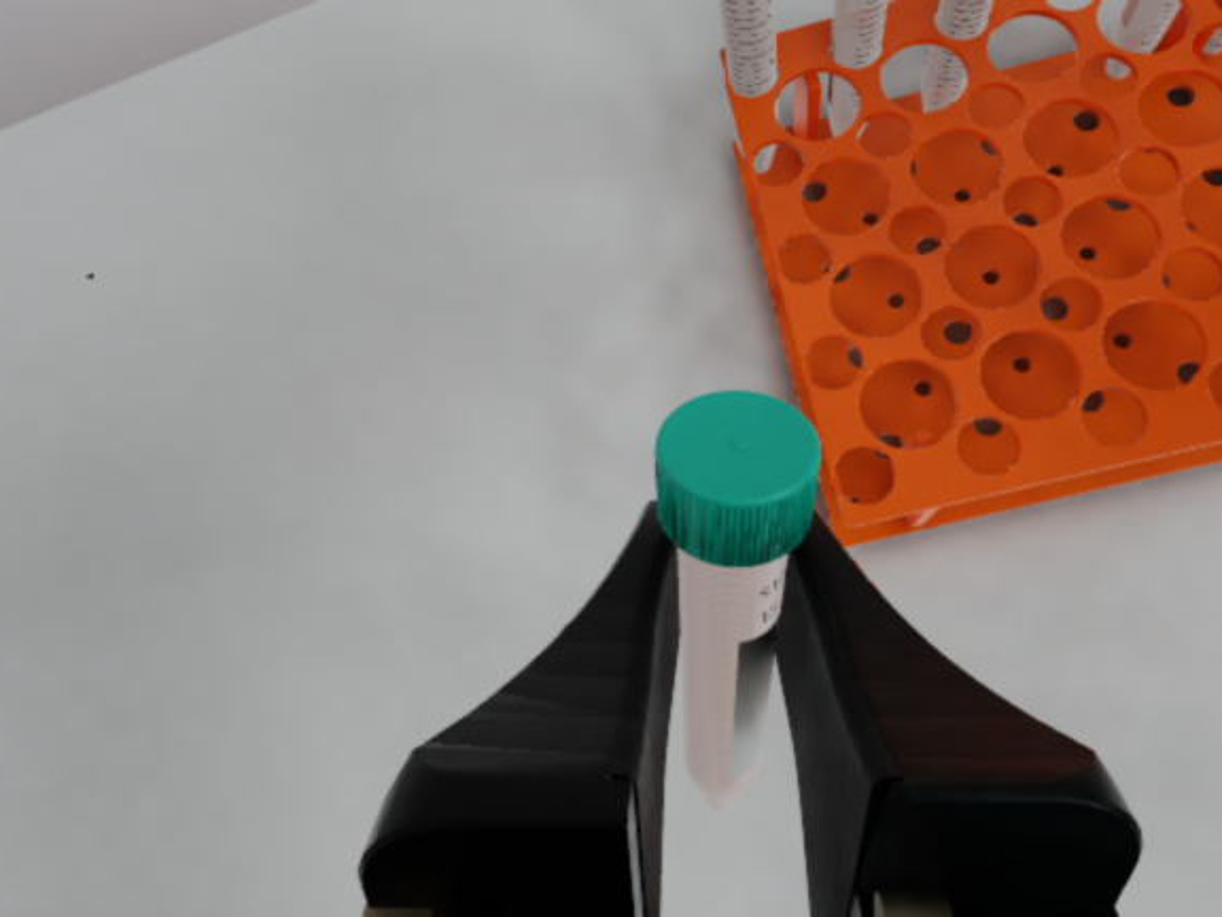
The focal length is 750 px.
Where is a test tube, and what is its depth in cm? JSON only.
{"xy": [722, 608], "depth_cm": 11.2}
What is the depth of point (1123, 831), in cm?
6.3
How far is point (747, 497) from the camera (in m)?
0.092
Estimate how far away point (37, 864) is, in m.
0.281
